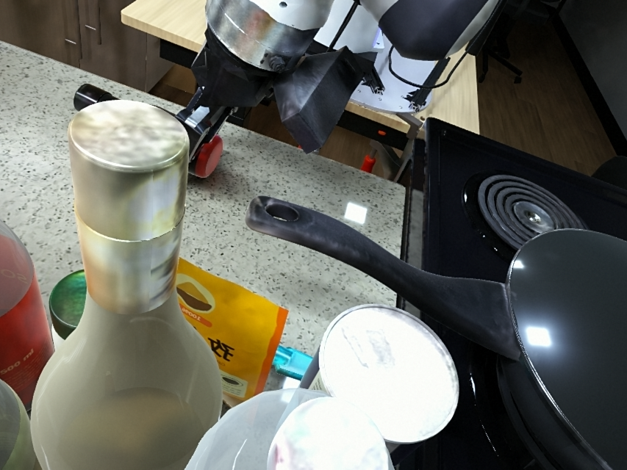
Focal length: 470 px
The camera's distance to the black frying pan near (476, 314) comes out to 330 mm.
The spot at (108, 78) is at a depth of 1487 mm.
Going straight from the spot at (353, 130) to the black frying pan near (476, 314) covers 614 mm.
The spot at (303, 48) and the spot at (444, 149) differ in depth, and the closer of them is the spot at (303, 48).
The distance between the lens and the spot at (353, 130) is 886 mm.
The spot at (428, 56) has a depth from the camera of 386 mm.
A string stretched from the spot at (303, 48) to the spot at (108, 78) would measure 1316 mm.
